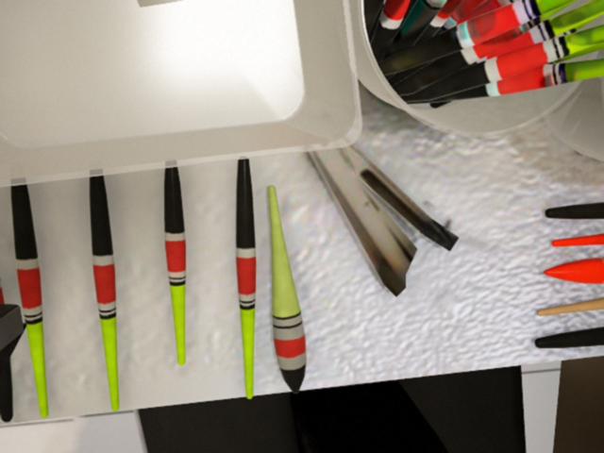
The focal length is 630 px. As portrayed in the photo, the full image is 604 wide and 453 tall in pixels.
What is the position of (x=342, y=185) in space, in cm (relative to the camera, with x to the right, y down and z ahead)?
(1.9, -2.0, 30.6)

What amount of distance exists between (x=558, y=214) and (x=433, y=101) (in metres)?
0.103

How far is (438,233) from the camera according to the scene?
12.65 inches

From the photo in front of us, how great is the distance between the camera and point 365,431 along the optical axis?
29.67 inches

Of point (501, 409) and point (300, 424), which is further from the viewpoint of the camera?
point (501, 409)

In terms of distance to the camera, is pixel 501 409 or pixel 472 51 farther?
pixel 501 409

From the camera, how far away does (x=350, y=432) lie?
0.756 meters

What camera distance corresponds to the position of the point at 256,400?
2.878 feet

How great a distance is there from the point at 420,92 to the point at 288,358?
0.472 ft

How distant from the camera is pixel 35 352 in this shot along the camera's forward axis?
0.301 m

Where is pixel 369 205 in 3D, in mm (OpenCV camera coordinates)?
(33, -10, 311)

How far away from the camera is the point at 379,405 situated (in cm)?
80.5

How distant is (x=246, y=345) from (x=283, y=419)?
23.94 inches

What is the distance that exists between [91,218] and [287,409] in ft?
2.148

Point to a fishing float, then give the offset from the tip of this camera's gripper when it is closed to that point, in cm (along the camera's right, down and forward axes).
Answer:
(424, 52), offset (12.6, -3.3, 11.4)

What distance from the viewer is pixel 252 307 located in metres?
0.317

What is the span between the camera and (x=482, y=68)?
10.45 inches

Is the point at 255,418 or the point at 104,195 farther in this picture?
the point at 255,418
